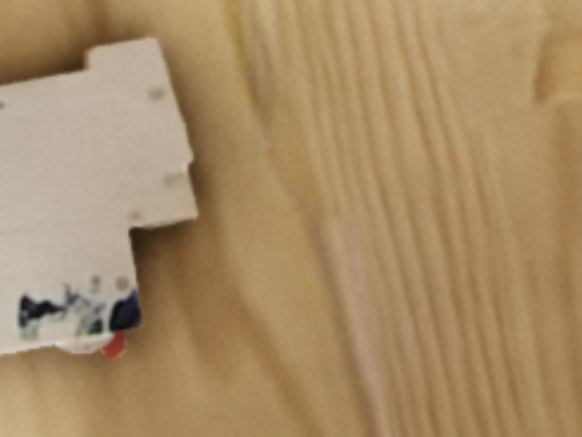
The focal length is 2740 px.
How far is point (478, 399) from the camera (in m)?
0.640
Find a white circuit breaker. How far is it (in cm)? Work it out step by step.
Position in the image: (20, 218)
Opposite edges: (7, 83), (48, 343)
Apparent size = sqrt((48 - 7)**2 + (343 - 83)**2) = 263 px
Actual size ~ 5.9 cm
Distance = focal length * actual size / apparent size = 2740 * 5.9 / 263 = 61.5 cm
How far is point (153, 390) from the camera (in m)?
0.638
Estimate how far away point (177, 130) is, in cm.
62.5
